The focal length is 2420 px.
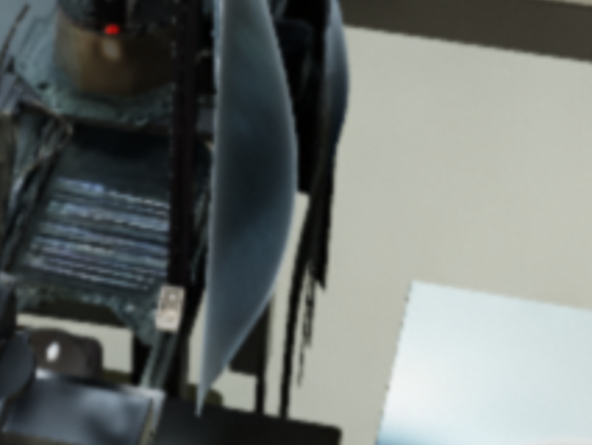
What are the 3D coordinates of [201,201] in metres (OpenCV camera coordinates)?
(-0.089, -0.020, 2.293)

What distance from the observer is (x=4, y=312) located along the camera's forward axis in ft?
6.555

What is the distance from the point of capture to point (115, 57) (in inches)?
92.59

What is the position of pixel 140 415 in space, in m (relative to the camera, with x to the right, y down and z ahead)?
(-0.130, 0.161, 2.016)

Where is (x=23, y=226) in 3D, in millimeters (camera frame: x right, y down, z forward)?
(-254, 4, 2252)

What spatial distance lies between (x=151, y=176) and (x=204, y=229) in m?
0.106

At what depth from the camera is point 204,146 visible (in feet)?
7.831

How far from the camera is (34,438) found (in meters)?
1.990

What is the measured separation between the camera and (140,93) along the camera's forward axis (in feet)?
7.825

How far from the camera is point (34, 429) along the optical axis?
199.6cm

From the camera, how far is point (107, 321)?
7.269ft

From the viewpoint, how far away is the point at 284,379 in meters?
2.690

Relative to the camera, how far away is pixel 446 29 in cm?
380.0
